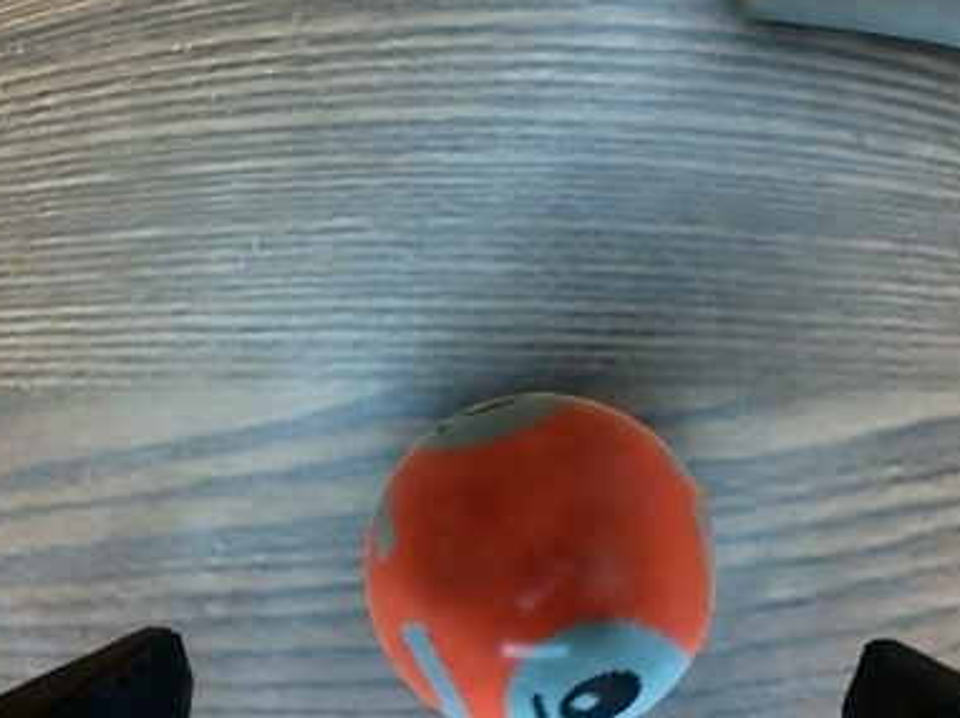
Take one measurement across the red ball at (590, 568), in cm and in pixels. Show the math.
Real size: about 5.3 cm
Edges: (365, 568), (718, 568)
Size in pixels = 718 - 365 = 353 px
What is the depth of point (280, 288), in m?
0.154
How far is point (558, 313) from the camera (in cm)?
14.9
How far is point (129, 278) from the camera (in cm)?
15.7
